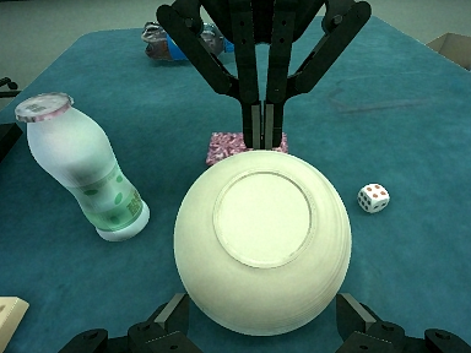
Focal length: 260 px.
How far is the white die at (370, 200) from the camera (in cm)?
21.5
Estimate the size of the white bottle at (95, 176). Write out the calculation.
Actual span ~ 11.3 cm
Edges: (29, 98), (142, 230)
Span in the image = sqrt((142 - 29)**2 + (230 - 98)**2) = 174 px
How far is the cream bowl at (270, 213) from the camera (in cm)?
13.7
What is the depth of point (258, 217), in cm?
12.4
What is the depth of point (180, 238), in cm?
13.5
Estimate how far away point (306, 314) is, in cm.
12.8
